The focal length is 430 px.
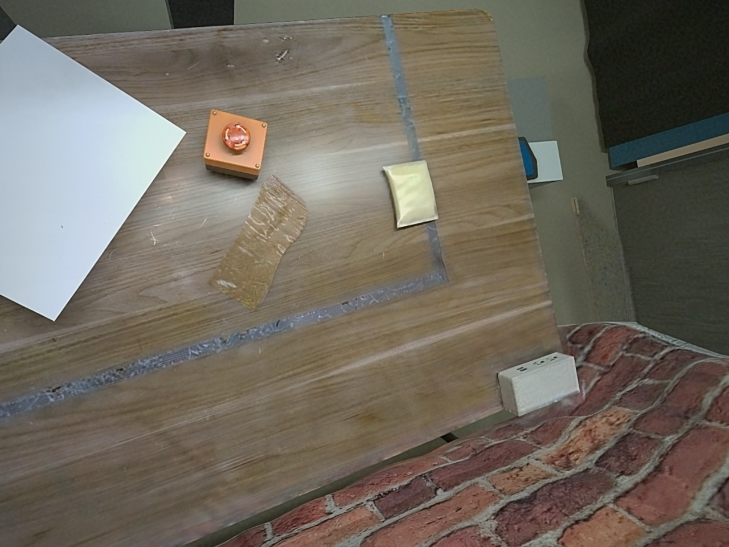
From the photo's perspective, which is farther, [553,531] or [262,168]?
[262,168]

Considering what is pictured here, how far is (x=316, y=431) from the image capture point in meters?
0.68

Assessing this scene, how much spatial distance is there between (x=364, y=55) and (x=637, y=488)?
2.448 ft

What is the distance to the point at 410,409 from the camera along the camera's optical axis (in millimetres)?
733

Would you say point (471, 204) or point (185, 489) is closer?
point (185, 489)

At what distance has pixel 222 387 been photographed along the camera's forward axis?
640 mm

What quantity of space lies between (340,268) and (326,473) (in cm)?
33.3

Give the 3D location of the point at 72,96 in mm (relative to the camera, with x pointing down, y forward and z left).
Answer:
(-214, 514, 353)

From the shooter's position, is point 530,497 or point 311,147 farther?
point 311,147

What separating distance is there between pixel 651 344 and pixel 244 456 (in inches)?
30.02

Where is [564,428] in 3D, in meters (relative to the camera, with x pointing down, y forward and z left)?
(0.258, 0.711, -0.335)

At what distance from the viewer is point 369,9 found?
1.64 m

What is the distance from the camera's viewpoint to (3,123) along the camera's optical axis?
19.38 inches

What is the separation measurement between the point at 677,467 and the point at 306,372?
20.34 inches

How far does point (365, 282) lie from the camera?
0.71m

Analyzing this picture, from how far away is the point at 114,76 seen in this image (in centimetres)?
60.2

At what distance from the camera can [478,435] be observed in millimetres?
822
